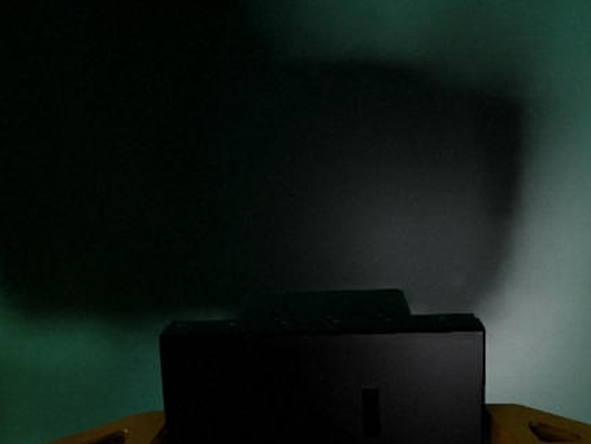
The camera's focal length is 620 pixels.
What's the distance from my viewpoint to the point at (504, 74) (centimetres)? Round it. Digits only. Answer: 14
In this picture, how far from the camera is the point at (443, 204) (centimetres)? Round it. Digits only. Answer: 15
Say the depth of the point at (0, 178). (Unit: centimetres) Round it. Digits only. Answer: 15
Let me know the depth of the point at (71, 163). (Unit: centimetres) Round it. Digits only. Answer: 15
How far is the point at (530, 253) from me, looking through this camera (centimetres)? Round it. Digits only. Answer: 15
Estimate the distance between the camera and the point at (469, 343). (Unit: centimetres) Round it. Digits only. Answer: 8
Given 33 cm, is the point at (532, 15) nearer the camera than that? Write 1 for yes and 0 for no. Answer: 1
How much is the distance from the point at (71, 163) to the point at (504, 74) (centimetres)? Round it. Digits only. Answer: 11
